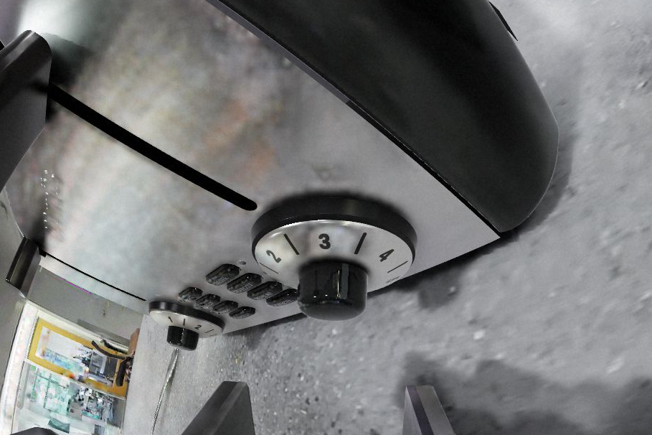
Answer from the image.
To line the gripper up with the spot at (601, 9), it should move 13.2 cm right and 15.3 cm up.
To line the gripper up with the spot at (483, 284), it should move 5.4 cm right and 2.9 cm up.
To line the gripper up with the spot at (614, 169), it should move 9.7 cm right and 6.8 cm up.
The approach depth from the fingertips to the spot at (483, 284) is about 3.2 cm.
